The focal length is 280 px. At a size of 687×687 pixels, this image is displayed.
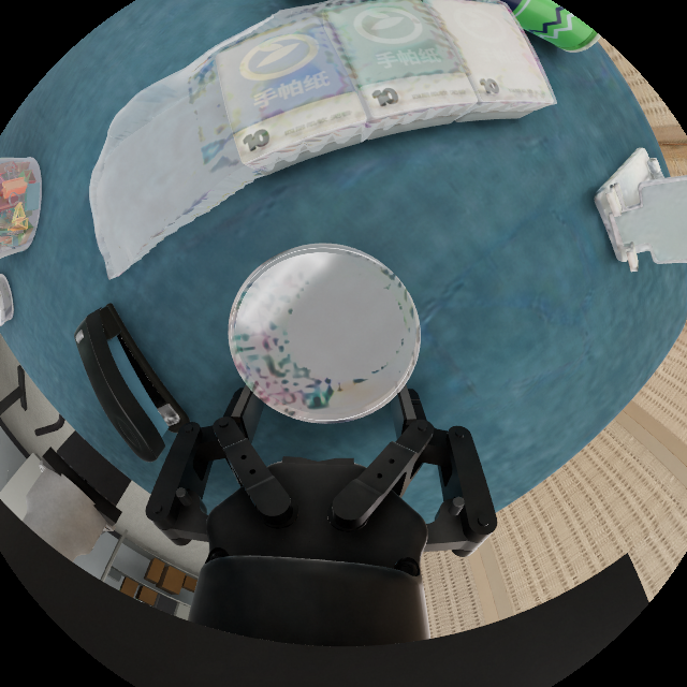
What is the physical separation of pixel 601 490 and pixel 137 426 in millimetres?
794

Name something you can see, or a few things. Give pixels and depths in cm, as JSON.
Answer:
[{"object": "clear plastic pack", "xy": [313, 110], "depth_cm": 8.5}, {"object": "black stapler", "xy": [110, 357], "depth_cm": 14.3}]

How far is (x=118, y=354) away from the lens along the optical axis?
6.10 inches

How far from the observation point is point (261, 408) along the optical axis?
0.168 meters

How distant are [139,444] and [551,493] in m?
0.775

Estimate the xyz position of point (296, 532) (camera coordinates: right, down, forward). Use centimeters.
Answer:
(-1.6, 6.6, 7.9)

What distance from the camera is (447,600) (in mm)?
437

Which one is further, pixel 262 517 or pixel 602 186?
pixel 602 186

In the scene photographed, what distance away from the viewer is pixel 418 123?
10.8 cm

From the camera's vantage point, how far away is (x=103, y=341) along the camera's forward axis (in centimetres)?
14.1

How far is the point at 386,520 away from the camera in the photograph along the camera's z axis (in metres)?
0.084

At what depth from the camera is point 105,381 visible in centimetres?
13.6

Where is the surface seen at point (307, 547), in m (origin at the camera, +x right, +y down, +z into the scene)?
(-0.012, 0.068, 0.074)

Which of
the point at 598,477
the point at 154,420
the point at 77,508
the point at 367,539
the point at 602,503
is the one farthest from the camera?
the point at 598,477

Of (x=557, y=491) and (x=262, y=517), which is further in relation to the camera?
(x=557, y=491)

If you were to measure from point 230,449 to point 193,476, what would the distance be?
0.027 meters

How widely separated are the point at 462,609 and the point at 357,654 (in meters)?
0.766

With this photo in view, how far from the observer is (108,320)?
5.93 inches
